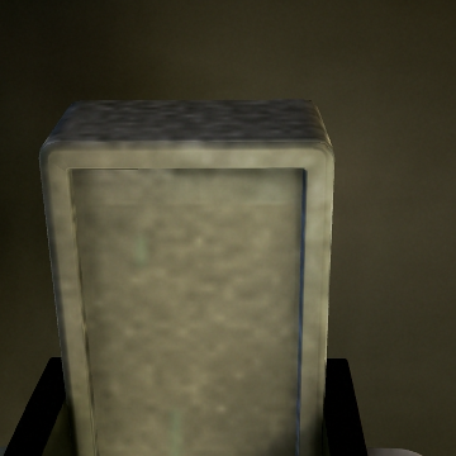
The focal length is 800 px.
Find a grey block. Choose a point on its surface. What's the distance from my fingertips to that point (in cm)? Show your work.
Where the fingertips would meet: pixel (200, 390), depth ≈ 17.7 cm
Grey block: pixel (221, 299), depth ≈ 14.6 cm
Ahead = object depth − fingertip depth = 14.6 − 17.7 = -3.1 cm
Right of the fingertips ≈ 0.5 cm
Down from the fingertips ≈ -2.3 cm
Straight-line distance = √(ahead² + right² + down²) = √((-3.1)² + 0.5² + (-2.3)²) = 3.9 cm
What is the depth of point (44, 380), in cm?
16.0
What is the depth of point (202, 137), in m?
0.134
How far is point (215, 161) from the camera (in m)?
0.134
